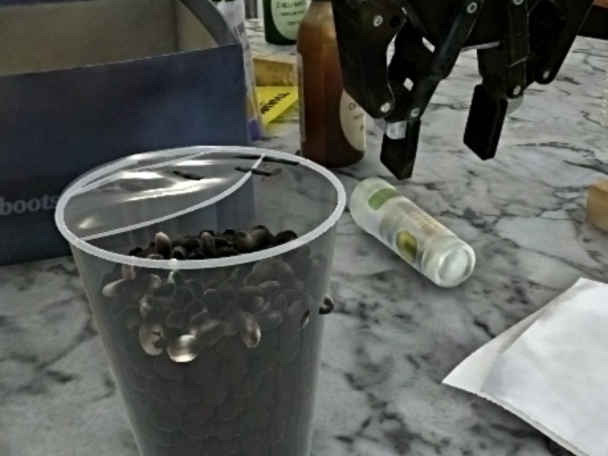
Question: the camera and the small white tube at 432,256 less than 600 mm apart? Yes or no?
Answer: yes

Question: the camera and the dark filled cup at 237,342 less than 100 mm apart? Yes or no?
Answer: no

Question: the camera and the point at 164,12 less than 400 mm apart? Yes or no?
Answer: no

